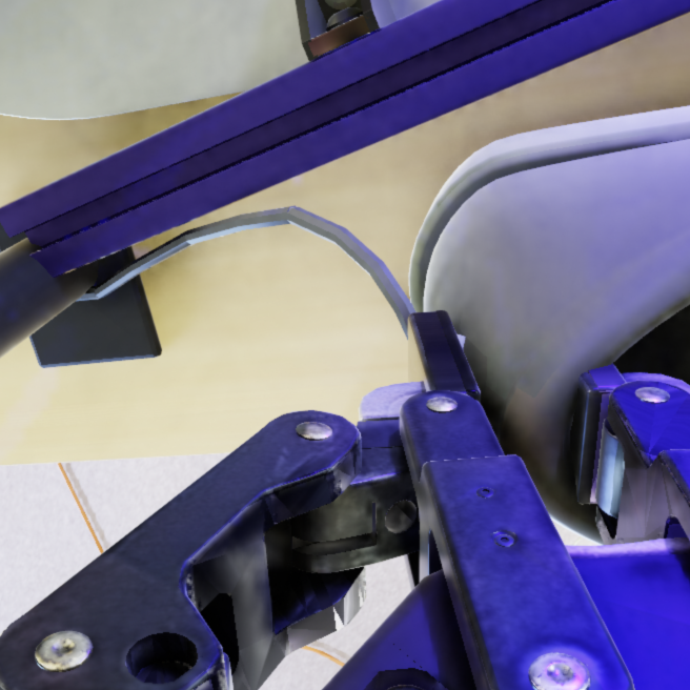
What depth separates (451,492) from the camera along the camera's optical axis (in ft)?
0.317

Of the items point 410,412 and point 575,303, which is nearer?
point 410,412

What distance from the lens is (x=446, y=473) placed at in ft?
0.329

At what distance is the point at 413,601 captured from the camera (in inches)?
3.57

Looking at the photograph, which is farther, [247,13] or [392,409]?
[247,13]

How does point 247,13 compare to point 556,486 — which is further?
point 247,13

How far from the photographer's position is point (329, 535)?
0.119 m

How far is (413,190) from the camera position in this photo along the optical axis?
25.4cm

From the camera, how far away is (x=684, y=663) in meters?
0.081

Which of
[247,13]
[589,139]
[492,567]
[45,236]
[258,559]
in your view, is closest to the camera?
[492,567]

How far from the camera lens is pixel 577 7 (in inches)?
8.04

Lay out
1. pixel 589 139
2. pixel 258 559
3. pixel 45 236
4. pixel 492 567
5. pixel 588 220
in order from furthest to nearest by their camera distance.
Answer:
pixel 45 236
pixel 589 139
pixel 588 220
pixel 258 559
pixel 492 567

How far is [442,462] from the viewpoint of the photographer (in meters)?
0.103

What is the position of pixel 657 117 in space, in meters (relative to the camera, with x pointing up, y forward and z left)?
(0.052, 0.200, -0.072)

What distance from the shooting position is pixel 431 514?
97 mm

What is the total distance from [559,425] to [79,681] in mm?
86

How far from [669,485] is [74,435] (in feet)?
0.848

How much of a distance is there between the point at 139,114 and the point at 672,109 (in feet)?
0.499

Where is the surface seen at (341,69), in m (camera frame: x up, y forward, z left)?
(0.068, 0.214, 0.001)

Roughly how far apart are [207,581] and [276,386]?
195 mm

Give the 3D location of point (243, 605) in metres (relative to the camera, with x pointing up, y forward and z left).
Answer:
(-0.032, 0.104, 0.012)

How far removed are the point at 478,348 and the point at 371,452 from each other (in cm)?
3.9

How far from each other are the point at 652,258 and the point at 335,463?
0.071m
